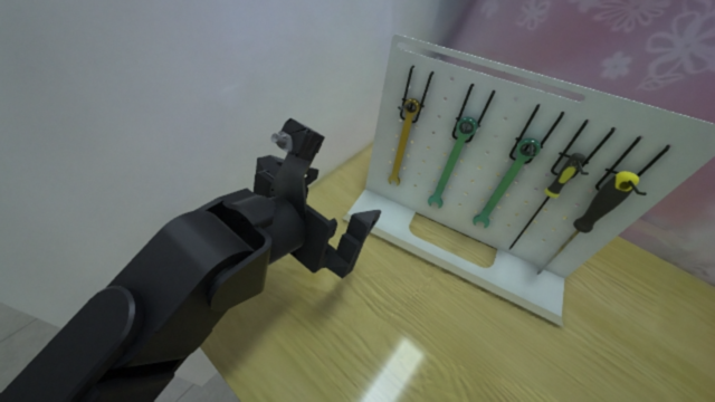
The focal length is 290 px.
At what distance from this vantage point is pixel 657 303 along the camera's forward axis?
17.52 inches

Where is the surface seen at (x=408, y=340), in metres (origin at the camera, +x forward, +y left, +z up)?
(0.387, -0.068, -0.185)

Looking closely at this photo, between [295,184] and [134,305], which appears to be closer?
[134,305]

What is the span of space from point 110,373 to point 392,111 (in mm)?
401

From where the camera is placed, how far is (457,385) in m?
0.357

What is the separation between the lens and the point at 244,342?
372mm

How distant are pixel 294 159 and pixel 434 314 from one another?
300mm

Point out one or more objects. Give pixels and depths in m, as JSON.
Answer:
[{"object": "white pegboard", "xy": [620, 114], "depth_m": 0.303}, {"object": "gold wrench", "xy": [401, 142], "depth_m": 0.441}, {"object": "green wrench", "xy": [499, 190], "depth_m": 0.409}]

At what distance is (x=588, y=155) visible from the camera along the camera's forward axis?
0.340m

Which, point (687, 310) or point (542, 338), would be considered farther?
point (687, 310)

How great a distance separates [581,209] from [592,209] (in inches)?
1.31

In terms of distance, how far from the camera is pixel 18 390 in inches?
6.92

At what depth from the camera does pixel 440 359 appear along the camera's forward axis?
37.5cm

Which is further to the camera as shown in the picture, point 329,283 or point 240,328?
point 329,283

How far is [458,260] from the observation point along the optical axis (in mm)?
467

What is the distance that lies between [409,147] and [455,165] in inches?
2.90

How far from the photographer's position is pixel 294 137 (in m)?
0.231

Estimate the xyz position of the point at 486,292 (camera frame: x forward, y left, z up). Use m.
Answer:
(0.438, -0.194, -0.137)
